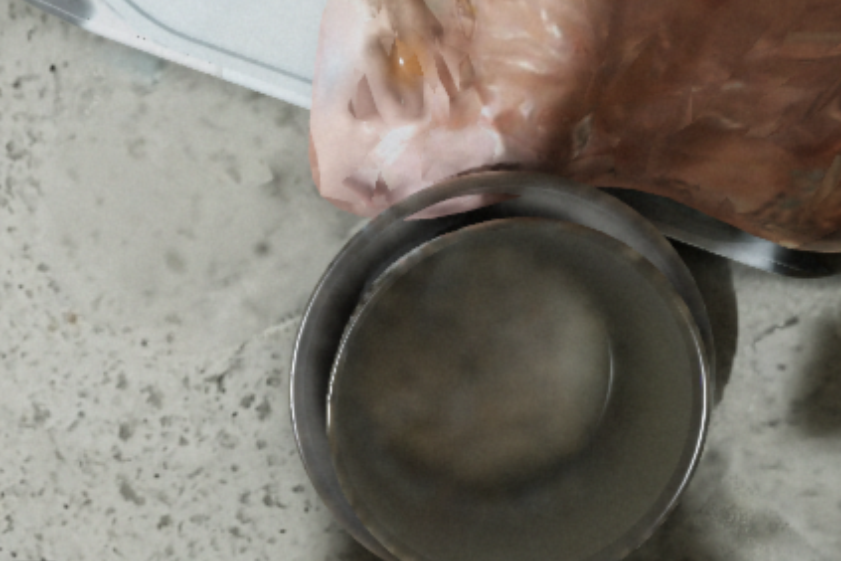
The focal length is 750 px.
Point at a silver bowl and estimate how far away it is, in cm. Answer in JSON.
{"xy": [500, 398], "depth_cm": 25.6}
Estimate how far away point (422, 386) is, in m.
0.254
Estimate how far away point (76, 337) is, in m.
0.250
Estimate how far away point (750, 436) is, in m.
0.265
